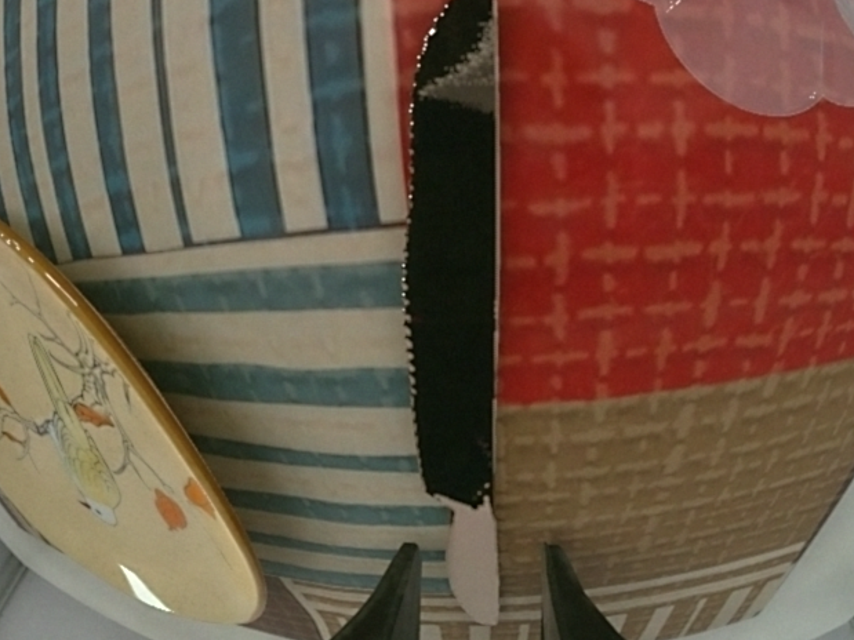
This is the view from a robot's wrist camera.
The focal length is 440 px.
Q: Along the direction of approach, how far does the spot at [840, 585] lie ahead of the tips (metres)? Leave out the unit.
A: 0.072
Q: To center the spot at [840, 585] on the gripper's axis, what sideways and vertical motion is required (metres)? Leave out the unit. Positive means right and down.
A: +0.272, +0.152
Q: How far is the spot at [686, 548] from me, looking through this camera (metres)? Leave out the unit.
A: 0.133
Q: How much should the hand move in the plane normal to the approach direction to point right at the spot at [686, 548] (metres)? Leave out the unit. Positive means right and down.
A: +0.078, +0.012
